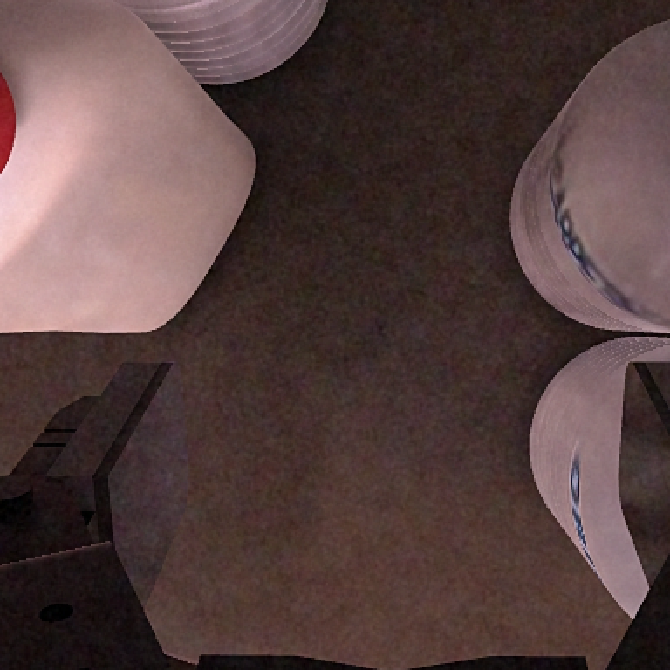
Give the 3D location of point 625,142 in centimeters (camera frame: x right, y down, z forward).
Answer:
(7.3, -4.8, 29.0)

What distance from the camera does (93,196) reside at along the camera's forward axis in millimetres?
272

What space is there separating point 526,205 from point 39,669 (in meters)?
0.325

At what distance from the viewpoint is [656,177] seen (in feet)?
0.924

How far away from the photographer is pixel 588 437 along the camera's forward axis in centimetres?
32.0

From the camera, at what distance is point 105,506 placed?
0.411 ft

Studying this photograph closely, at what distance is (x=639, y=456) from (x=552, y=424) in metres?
0.250

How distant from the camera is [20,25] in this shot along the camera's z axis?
23.4 centimetres

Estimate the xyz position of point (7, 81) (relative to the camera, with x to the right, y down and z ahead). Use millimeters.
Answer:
(-61, -48, 224)

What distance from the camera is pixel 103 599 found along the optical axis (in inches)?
3.57

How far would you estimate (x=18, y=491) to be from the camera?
116 mm

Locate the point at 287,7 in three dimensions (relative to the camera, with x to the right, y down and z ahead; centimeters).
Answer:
(-1.6, -11.1, 39.8)

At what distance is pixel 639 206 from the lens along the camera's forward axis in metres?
0.288

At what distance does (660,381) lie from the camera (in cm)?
14.5
